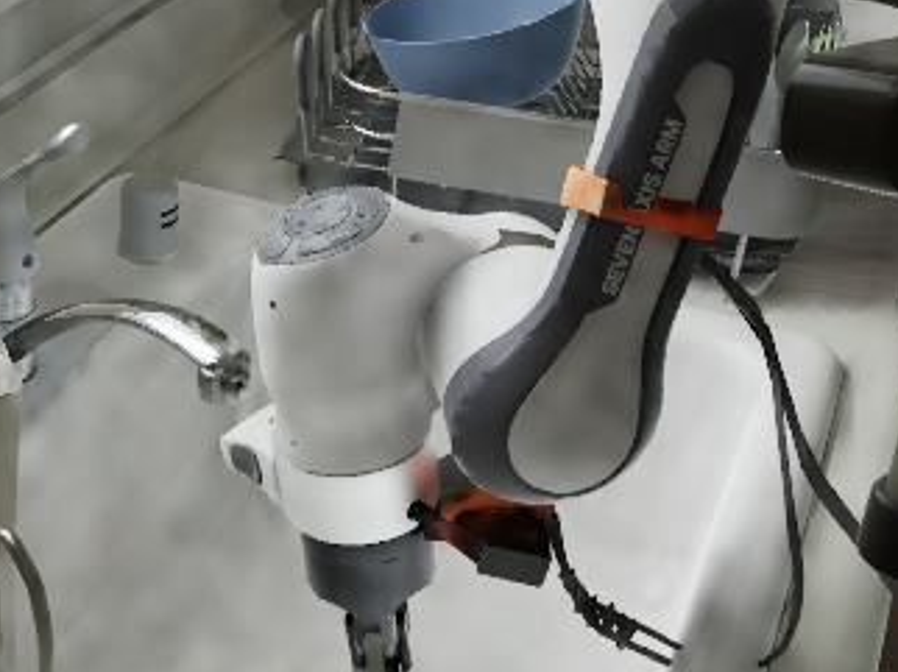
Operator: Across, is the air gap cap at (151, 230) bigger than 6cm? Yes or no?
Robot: no
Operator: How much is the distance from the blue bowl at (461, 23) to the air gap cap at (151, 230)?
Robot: about 34.9cm
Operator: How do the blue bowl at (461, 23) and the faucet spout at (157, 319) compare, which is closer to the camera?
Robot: the faucet spout
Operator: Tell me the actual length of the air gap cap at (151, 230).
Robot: about 6.3cm
